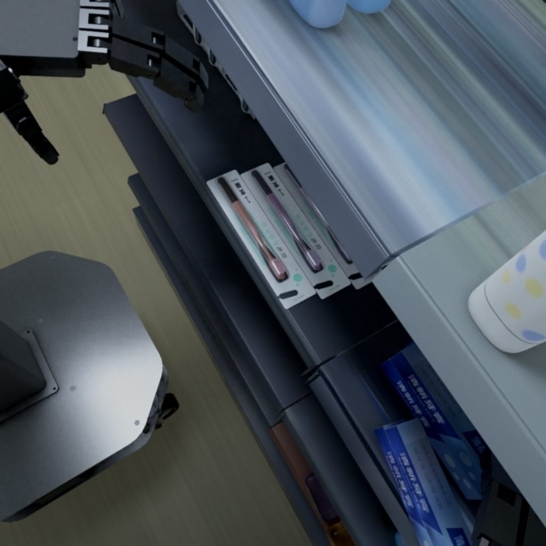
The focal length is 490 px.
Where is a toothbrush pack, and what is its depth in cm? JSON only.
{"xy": [244, 216], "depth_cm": 71.8}
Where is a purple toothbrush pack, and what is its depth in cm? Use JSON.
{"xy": [310, 254], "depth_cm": 70.0}
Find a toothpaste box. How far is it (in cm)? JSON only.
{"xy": [412, 444], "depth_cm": 54.8}
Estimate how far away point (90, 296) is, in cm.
125.7
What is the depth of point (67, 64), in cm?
52.3
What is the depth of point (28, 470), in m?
1.081
